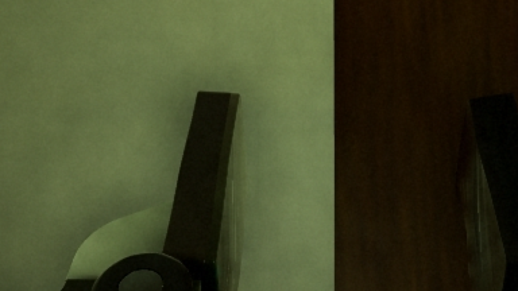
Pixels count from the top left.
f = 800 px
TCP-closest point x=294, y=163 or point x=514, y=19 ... point x=294, y=163
